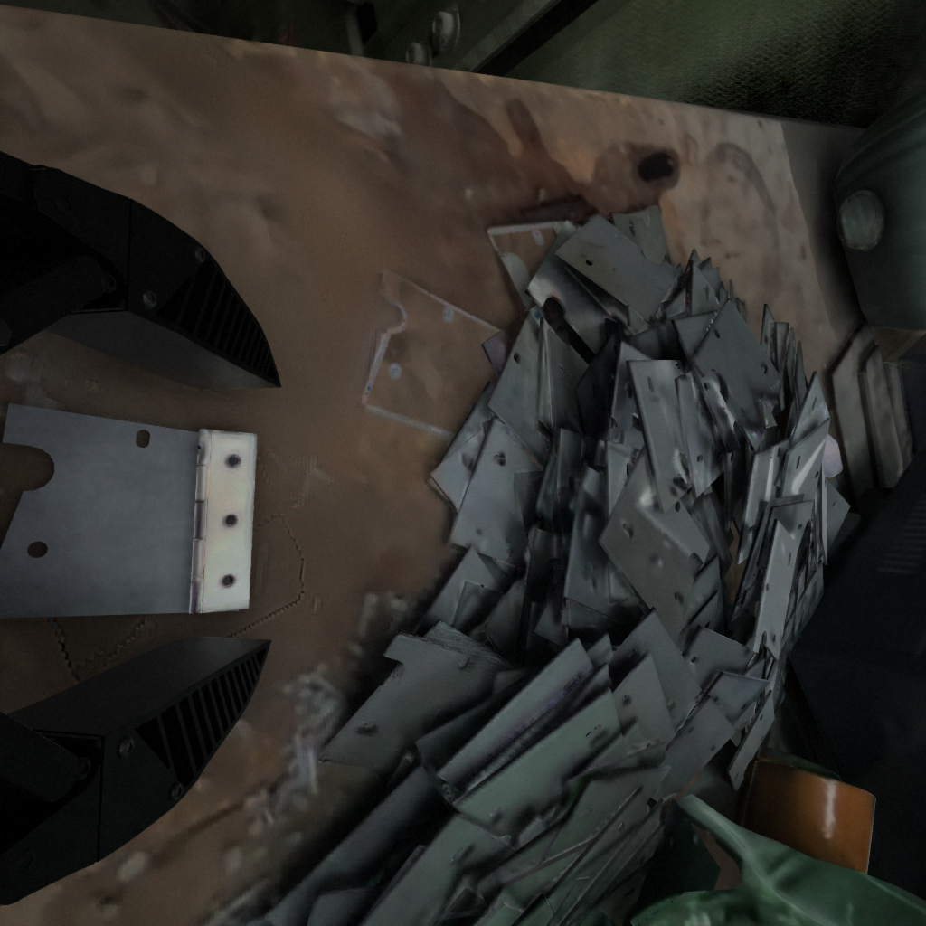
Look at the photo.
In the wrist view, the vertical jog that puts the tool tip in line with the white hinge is 1.4 cm down.
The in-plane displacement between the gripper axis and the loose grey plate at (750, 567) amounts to 19.1 cm to the right and 3.2 cm down.
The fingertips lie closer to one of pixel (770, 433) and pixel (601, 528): pixel (601, 528).
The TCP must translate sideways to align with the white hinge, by 1.1 cm to the left.
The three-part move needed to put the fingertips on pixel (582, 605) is 10.2 cm to the right, 3.9 cm down and 7.2 cm forward.
